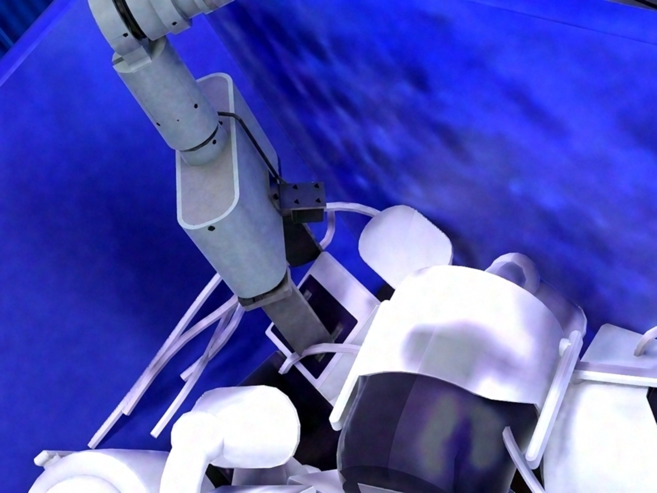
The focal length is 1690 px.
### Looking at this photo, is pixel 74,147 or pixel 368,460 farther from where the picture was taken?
Pixel 74,147

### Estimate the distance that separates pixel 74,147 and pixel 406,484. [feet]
1.2 ft

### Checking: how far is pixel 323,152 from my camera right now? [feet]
4.6 ft

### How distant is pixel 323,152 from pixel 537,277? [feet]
0.8 ft

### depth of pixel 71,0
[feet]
4.1 ft

